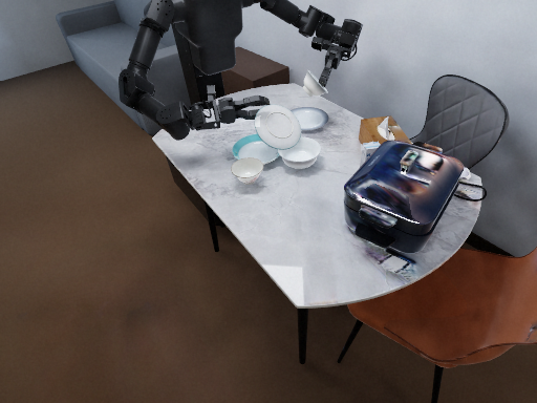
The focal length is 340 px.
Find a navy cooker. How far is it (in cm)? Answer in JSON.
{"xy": [426, 184], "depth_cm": 88.2}
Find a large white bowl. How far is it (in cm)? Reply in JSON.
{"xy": [302, 149], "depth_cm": 132.1}
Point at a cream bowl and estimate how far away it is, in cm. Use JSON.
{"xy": [240, 168], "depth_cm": 123.0}
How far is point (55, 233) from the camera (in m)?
2.170
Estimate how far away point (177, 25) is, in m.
1.494
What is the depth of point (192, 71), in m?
1.684
